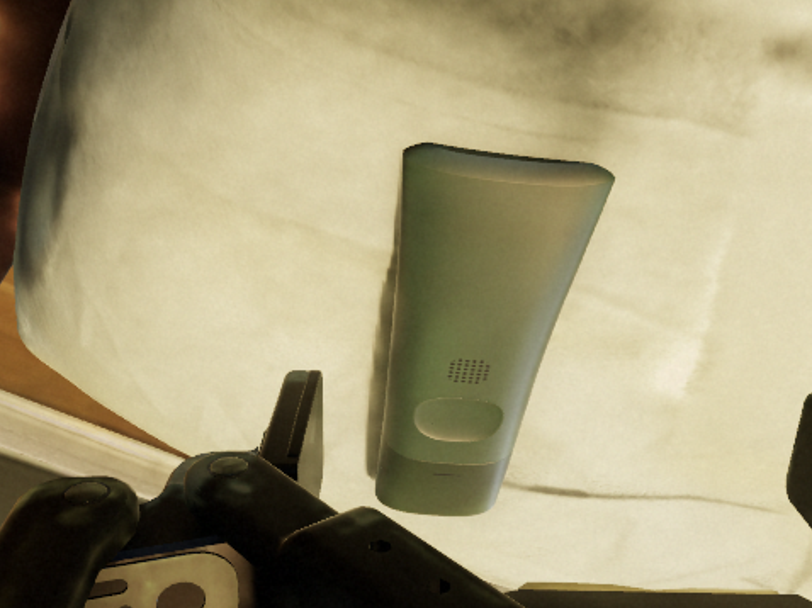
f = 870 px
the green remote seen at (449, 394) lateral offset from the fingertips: Left 1.5 cm.
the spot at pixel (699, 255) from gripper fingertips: 8.5 cm.
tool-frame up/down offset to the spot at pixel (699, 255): Up 1.2 cm.
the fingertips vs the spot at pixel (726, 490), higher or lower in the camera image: Higher.
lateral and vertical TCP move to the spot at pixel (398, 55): Left 3.0 cm, then up 6.2 cm.
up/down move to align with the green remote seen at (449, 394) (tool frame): Down 3.8 cm.
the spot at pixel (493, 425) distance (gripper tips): 11.7 cm.
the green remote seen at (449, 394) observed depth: 27.1 cm.
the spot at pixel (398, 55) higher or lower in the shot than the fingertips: Higher.
